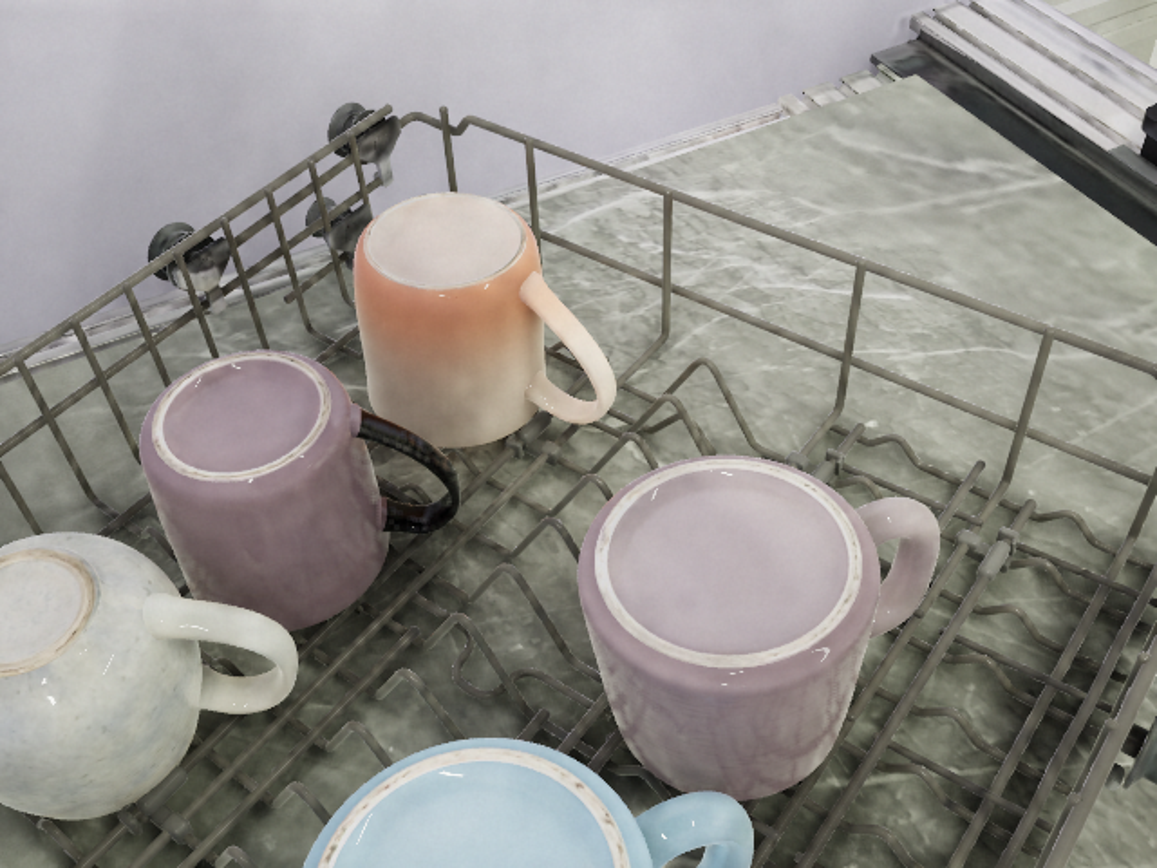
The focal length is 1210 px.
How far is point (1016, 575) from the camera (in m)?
0.517
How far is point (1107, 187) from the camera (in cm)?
71.8
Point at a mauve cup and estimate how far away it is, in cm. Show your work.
Position in the image: (700, 603)
Edge pixels: (578, 585), (862, 663)
Apparent size = sqrt((862 - 578)^2 + (663 - 585)^2) = 295 px
Real size ≈ 9.7 cm
Distance from the camera = focal length * real size / apparent size = 1210 * 9.7 / 295 = 39.8 cm
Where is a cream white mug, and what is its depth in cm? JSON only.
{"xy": [105, 698], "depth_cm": 40.7}
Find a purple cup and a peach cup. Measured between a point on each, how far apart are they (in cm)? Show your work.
Purple cup: at (306, 545), depth ≈ 47.4 cm
Peach cup: at (418, 277), depth ≈ 52.3 cm
Gap in the image plane ≈ 11.8 cm
Depth gap = 52.3 - 47.4 = 4.9 cm
Straight-line distance = sqrt(gap in the image plane^2 + depth gap^2) = sqrt(11.8^2 + 4.9^2) = 12.8 cm
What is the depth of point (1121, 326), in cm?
61.9
